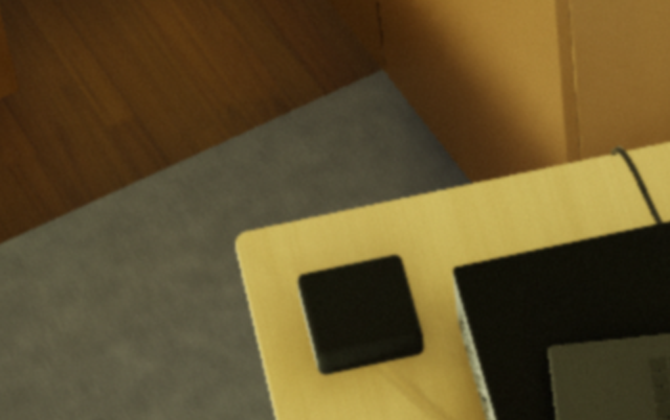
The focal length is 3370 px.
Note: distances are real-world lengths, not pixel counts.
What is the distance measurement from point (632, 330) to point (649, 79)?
1023mm

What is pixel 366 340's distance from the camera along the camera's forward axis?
3370 mm

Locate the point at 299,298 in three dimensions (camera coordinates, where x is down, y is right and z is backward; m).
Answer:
(0.090, -0.036, -3.463)

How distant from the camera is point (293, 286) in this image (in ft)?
11.397

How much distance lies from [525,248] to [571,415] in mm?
322

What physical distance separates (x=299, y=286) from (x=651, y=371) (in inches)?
15.98

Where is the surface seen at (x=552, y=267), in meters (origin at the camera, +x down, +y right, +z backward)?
(0.057, 0.216, -3.341)

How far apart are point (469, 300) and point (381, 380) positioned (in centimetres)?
13.2

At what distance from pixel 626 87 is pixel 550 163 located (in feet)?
0.559

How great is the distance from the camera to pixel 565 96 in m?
4.202

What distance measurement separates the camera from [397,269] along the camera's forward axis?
342.8cm

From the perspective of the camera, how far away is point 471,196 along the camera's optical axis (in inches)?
139.05

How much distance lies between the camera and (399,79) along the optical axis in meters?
4.816

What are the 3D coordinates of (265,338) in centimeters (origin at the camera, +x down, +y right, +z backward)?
(13.1, -7.1, -343.2)

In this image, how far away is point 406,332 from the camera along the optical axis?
3.372 meters

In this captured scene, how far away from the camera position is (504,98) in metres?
4.411

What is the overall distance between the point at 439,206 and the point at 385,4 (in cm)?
122.6

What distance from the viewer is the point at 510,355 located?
3272mm
